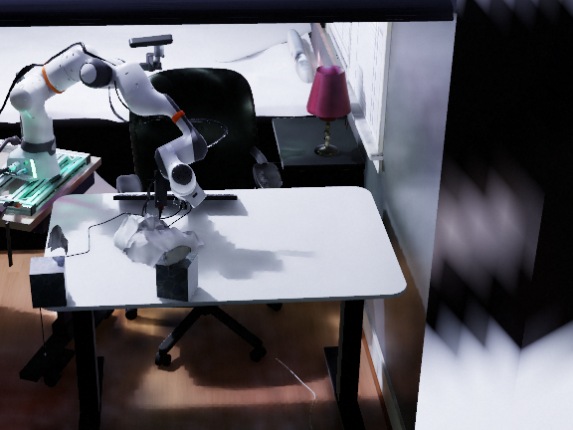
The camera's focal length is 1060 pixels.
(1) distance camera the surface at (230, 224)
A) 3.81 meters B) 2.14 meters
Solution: A)
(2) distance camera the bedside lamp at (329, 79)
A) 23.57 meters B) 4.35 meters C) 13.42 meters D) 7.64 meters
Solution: B)
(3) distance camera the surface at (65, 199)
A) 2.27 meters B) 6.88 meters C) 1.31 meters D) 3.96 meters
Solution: D)
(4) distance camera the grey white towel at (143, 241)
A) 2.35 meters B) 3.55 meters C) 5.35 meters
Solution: B)
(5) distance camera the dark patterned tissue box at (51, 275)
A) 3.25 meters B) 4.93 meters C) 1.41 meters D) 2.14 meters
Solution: A)
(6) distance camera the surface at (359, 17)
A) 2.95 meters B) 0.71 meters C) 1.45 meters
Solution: A)
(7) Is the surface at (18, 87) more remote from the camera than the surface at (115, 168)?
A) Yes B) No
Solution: B)
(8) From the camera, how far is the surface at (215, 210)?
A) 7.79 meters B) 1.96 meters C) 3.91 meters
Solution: C)
